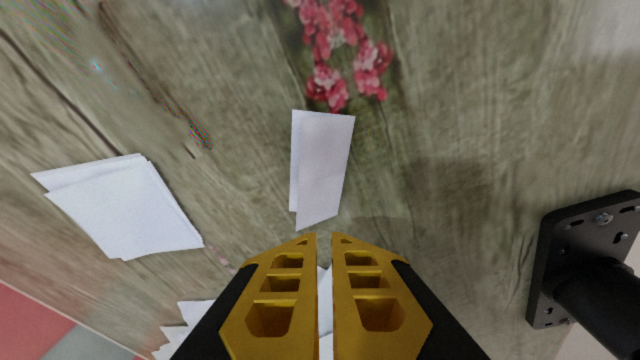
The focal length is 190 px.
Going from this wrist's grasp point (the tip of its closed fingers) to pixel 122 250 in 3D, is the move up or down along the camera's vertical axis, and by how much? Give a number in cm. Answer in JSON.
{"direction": "down", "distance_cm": 3.6}

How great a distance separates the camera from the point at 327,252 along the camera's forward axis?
0.608ft

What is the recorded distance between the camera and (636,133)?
13.3 cm

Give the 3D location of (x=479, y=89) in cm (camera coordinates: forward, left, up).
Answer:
(11.8, -10.1, 5.7)

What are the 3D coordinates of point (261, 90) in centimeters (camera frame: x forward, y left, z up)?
(11.7, 3.6, 5.6)

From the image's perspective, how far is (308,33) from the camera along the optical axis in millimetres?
104

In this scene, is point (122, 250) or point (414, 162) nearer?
point (414, 162)

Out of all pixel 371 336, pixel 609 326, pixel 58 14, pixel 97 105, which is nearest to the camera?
pixel 371 336

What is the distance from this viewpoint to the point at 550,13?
0.332 ft

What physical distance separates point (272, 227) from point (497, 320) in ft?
1.06

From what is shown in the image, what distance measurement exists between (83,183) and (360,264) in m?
0.21

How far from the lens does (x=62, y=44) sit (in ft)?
0.34

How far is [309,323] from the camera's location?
4.1 cm

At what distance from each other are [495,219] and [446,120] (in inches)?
4.42

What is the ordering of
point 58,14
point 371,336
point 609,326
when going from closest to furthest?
point 371,336, point 58,14, point 609,326

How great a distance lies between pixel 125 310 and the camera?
0.23 metres

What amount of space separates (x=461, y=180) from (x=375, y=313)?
142mm

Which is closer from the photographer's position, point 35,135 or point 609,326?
point 35,135

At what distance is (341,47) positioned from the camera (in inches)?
4.22

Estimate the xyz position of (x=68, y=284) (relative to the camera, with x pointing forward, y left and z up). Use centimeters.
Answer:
(20.3, 27.2, -11.3)

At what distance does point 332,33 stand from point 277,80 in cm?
4.0

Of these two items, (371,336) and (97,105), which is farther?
(97,105)

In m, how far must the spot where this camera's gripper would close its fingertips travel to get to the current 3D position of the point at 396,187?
0.09

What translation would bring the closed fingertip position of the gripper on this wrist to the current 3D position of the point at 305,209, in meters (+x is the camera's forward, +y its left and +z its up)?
(0.038, 0.012, 0.008)

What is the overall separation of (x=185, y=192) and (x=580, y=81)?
0.28 m

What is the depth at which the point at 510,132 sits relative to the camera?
5.18 inches

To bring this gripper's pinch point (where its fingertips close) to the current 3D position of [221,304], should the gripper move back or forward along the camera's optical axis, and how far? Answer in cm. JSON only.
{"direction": "back", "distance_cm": 4.8}
